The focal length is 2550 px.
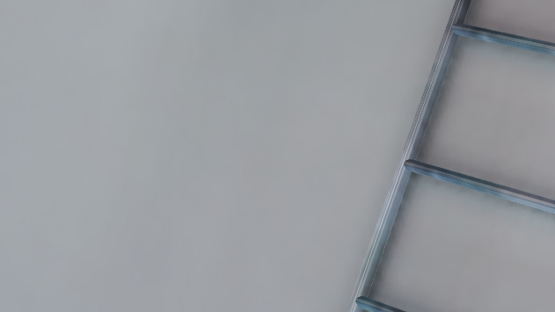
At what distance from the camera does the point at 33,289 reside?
20.65 inches

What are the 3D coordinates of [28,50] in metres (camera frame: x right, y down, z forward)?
(-0.054, -0.023, 0.554)

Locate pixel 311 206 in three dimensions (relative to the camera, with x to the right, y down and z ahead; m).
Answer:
(0.006, 0.009, 0.463)

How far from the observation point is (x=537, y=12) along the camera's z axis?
431 mm

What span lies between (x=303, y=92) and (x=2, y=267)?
0.312 ft

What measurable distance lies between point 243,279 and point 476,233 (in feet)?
0.20

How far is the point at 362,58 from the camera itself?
464 mm

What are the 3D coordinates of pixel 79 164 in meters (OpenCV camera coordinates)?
(-0.041, 0.002, 0.525)

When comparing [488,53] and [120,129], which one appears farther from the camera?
[120,129]

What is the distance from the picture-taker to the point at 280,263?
465 mm

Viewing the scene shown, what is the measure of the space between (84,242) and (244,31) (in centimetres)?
5.7

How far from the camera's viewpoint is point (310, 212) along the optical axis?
18.20 inches

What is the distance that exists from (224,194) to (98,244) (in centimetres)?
3.9

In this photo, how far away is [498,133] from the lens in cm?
43.0

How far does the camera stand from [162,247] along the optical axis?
19.46 inches

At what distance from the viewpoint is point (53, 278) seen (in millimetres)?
520

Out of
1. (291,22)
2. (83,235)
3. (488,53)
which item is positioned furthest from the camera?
(83,235)

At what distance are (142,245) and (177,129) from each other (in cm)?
2.4

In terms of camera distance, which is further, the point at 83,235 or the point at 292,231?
the point at 83,235

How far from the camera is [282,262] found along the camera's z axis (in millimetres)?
464

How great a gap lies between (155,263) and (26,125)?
6.5 centimetres

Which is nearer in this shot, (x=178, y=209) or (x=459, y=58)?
(x=459, y=58)

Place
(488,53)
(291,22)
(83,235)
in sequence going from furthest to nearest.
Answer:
1. (83,235)
2. (291,22)
3. (488,53)
